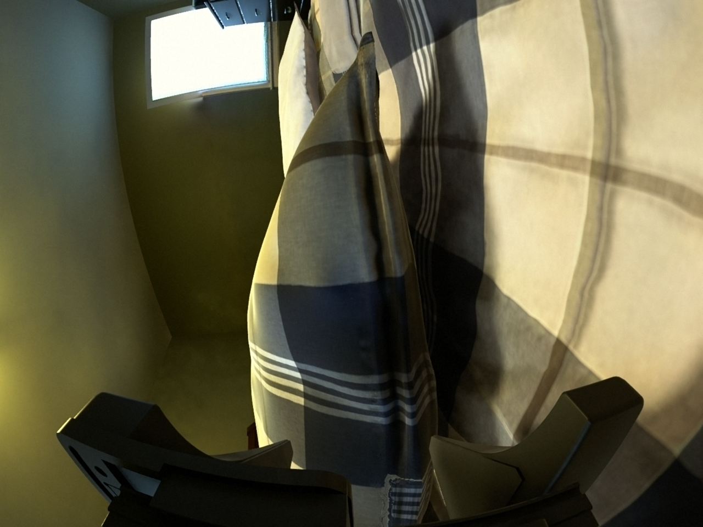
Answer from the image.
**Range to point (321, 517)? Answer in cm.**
3.0 centimeters

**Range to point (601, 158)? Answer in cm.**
7.6 centimeters

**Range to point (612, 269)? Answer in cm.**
8.0 centimeters

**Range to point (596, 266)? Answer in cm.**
8.7 centimeters

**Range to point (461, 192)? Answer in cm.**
18.2 centimeters

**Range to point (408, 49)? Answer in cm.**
20.5 centimeters

